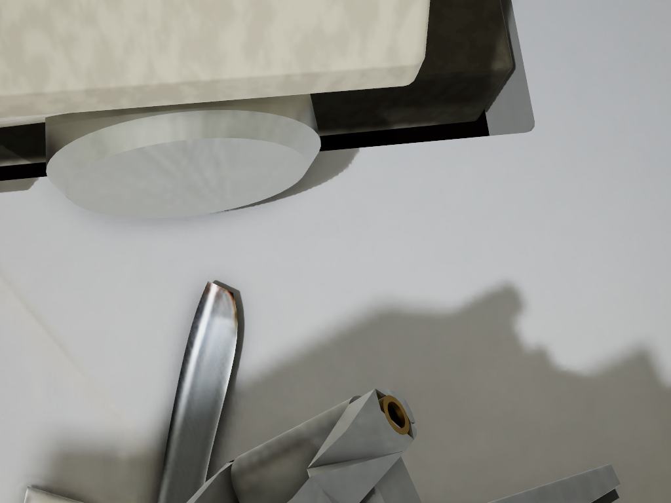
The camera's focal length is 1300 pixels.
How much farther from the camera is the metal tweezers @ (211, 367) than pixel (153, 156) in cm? 4.7cm.
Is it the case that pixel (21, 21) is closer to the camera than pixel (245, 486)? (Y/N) N.
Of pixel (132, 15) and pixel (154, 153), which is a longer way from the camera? Pixel (154, 153).
